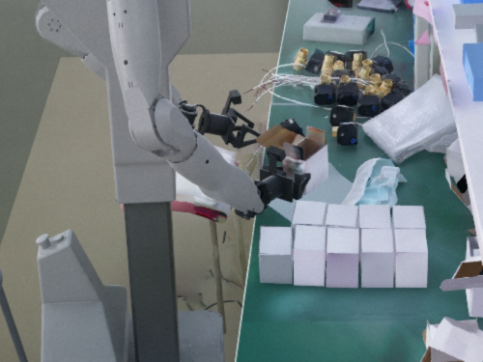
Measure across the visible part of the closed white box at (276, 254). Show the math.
Physical size ≈ 7.9 cm
Endpoints: (258, 254), (292, 254)
Size in pixels = 292 − 258 = 34 px
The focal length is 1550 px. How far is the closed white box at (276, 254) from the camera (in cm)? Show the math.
Depth = focal length × physical size / size in pixels = 1550 × 7.9 / 34 = 360.1 cm
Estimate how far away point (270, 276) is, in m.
3.70
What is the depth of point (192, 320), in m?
4.55
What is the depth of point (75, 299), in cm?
423.7
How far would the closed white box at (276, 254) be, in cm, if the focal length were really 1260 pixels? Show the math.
Depth = focal length × physical size / size in pixels = 1260 × 7.9 / 34 = 292.8 cm
